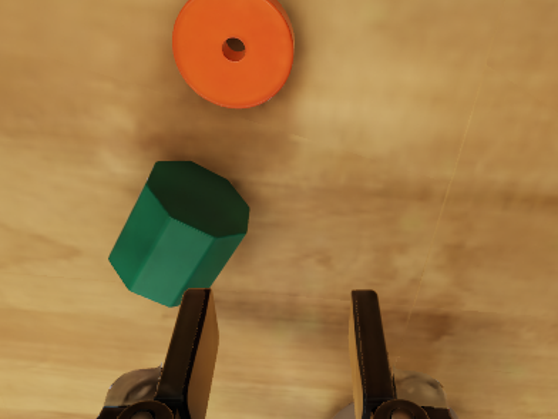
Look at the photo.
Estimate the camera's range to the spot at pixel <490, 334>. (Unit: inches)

9.9

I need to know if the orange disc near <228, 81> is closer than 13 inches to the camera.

Yes.

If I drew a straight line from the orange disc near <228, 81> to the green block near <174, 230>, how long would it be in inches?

2.0

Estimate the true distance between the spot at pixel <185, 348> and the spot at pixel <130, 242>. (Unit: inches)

2.8

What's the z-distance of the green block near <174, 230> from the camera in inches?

7.1

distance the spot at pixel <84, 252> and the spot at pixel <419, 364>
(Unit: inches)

6.5

